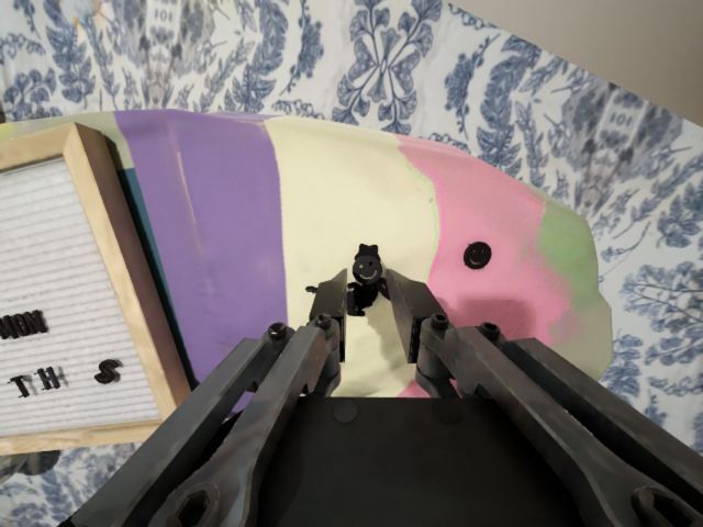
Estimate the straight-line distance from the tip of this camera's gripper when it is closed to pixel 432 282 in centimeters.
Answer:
4.9

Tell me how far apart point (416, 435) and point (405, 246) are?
0.373 feet

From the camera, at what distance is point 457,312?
6.34 inches

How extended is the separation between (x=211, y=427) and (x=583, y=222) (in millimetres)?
223

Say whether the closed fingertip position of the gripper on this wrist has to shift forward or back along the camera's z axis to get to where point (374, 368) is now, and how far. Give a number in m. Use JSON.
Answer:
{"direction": "forward", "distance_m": 0.033}

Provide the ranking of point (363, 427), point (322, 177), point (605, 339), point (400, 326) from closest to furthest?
point (363, 427) → point (400, 326) → point (322, 177) → point (605, 339)

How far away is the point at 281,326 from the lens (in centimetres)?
6.4

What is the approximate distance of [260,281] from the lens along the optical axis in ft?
0.50

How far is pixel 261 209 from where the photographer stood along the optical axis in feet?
0.47

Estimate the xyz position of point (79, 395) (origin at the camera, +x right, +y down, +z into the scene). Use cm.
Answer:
(-21.9, 10.7, 18.0)

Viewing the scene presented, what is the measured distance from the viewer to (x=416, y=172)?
5.42 inches

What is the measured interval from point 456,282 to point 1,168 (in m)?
0.31

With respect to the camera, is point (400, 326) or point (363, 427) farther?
point (400, 326)

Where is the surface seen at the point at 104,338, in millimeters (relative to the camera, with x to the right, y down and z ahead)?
(-186, 57, 168)

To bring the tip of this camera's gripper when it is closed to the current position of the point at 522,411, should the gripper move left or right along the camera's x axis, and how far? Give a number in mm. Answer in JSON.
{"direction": "right", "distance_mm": 20}

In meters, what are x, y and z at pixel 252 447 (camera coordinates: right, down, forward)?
(-0.014, 0.026, 0.032)

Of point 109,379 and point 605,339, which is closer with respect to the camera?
point 109,379

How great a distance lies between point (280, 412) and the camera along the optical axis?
37mm

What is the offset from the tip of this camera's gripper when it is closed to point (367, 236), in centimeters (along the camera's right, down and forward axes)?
(0.1, -2.3, 0.7)

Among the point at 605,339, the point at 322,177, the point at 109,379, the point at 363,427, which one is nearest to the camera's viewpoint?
the point at 363,427

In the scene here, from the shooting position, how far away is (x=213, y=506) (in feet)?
0.08

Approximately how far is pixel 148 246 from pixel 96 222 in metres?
0.03

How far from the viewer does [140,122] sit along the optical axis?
0.15m

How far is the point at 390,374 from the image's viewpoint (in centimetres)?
17.3

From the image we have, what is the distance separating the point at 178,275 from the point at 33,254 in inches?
3.90

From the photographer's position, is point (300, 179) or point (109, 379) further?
point (109, 379)

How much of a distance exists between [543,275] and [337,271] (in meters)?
0.15
